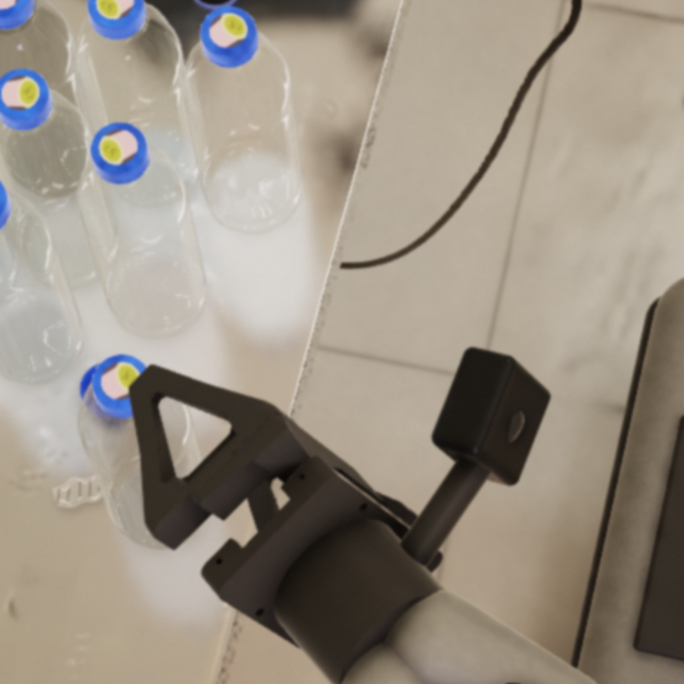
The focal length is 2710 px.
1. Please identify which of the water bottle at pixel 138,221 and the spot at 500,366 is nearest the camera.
the spot at 500,366
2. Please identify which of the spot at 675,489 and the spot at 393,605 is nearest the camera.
the spot at 393,605
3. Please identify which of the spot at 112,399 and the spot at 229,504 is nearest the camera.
the spot at 229,504
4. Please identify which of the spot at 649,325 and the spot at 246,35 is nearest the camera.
the spot at 246,35
